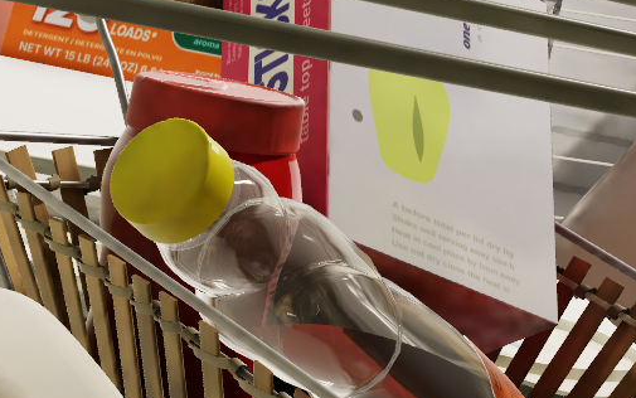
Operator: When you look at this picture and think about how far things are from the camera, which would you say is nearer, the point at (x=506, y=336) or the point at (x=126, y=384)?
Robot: the point at (x=126, y=384)
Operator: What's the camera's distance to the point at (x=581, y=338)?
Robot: roughly 95.6 centimeters
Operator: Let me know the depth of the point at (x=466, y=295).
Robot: roughly 91.2 centimeters
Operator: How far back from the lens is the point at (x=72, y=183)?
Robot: roughly 88.6 centimeters
